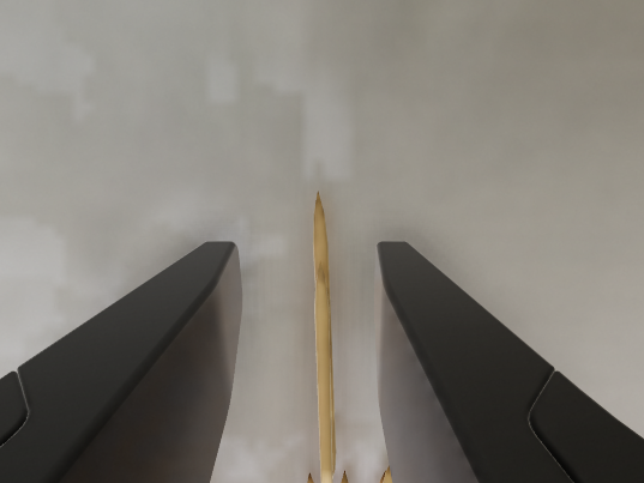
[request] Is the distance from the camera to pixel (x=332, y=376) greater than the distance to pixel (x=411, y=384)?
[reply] Yep.
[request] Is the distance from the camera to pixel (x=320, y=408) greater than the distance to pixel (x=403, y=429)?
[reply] Yep.
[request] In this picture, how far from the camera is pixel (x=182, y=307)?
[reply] Maybe 6.2 centimetres.
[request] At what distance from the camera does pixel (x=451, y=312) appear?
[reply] Somewhere near 6.0 centimetres.
